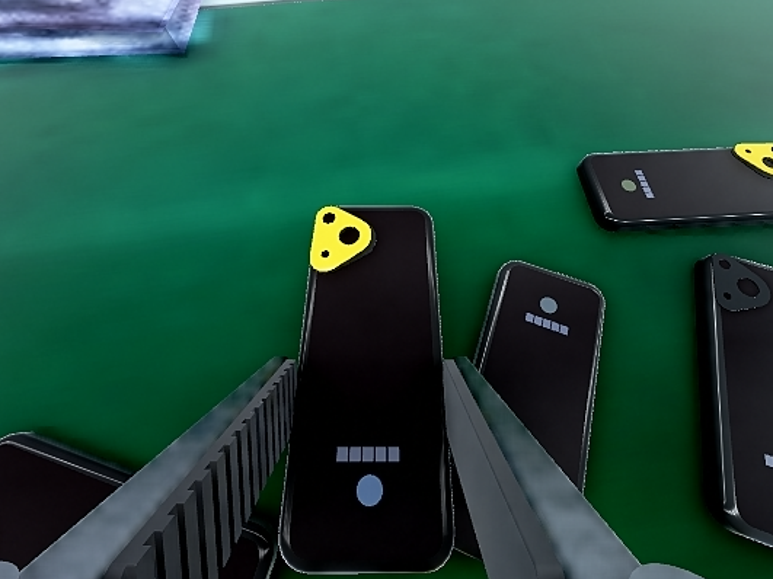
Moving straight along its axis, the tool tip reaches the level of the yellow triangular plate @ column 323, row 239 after 2 cm.
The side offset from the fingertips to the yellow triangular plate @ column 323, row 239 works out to 2 cm left.
